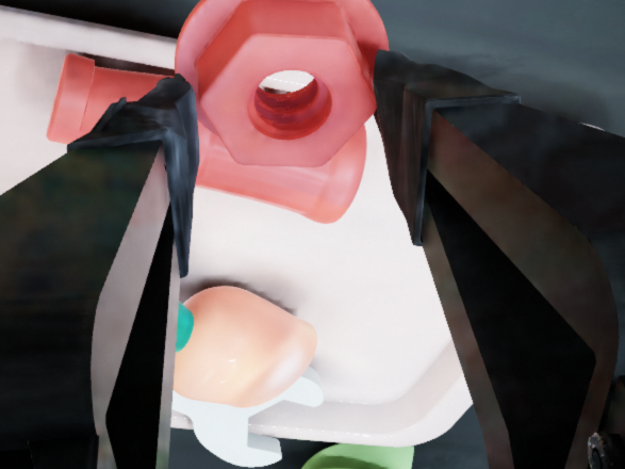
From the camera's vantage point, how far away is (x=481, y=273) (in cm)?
12.3

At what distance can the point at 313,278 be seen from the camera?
291 millimetres

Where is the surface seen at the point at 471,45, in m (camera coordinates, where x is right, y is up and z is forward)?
(0.040, 0.048, 0.239)

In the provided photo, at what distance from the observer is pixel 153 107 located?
0.128 metres

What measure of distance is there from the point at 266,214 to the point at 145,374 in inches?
6.17

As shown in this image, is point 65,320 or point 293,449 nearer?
point 65,320

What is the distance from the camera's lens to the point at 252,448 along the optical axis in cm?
32.2

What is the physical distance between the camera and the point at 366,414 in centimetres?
33.8

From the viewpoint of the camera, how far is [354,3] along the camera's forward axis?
14.4 centimetres

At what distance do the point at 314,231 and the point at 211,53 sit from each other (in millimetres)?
137

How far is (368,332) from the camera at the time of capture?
0.312 m

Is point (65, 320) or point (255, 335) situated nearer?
point (65, 320)

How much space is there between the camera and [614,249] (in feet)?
0.260

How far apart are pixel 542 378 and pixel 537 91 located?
152 mm

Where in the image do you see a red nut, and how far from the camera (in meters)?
(303, 35), 0.135 meters

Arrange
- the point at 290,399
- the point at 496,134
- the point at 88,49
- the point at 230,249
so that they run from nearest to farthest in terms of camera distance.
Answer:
the point at 496,134
the point at 88,49
the point at 230,249
the point at 290,399

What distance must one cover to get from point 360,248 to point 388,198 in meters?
0.021

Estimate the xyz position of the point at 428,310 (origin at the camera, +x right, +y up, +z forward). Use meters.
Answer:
(0.037, -0.024, 0.307)
